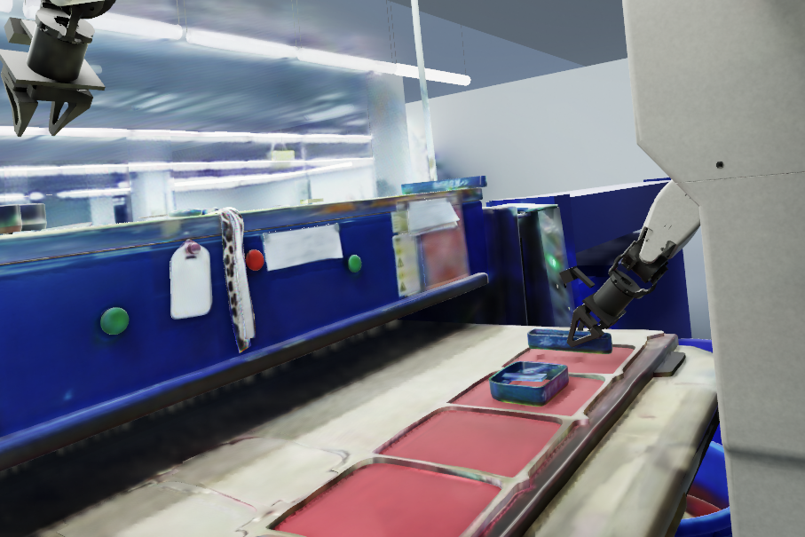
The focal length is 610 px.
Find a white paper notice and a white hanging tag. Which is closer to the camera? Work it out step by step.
White paper notice: at (302, 248), depth: about 110.0 cm
White hanging tag: at (185, 287), depth: about 89.3 cm
Depths: 89.3 < 110.0
Answer: white hanging tag
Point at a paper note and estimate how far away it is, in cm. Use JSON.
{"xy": [422, 216], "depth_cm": 140.9}
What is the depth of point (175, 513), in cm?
73.1
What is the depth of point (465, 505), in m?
0.700
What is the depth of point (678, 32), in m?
0.660
